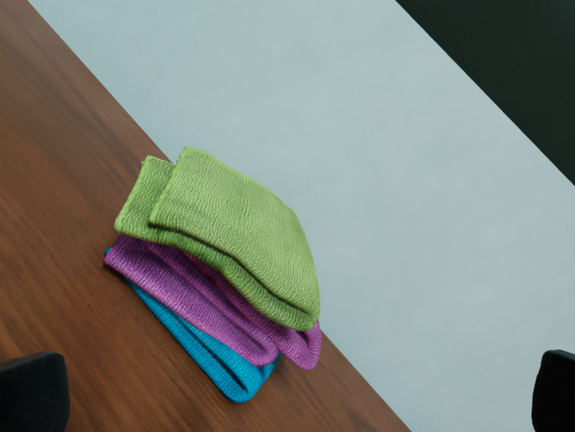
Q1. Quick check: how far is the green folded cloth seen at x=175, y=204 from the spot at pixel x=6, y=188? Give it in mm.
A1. About 129 millimetres.

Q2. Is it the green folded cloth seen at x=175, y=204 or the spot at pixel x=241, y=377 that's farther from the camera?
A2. The spot at pixel x=241, y=377.

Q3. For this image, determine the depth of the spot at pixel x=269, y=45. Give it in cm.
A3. About 47.5 centimetres.

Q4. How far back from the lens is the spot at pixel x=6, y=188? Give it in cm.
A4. About 26.4 centimetres.

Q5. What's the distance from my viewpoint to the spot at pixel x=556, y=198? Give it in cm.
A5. About 44.2 centimetres.

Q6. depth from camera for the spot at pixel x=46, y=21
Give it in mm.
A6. About 528 millimetres.

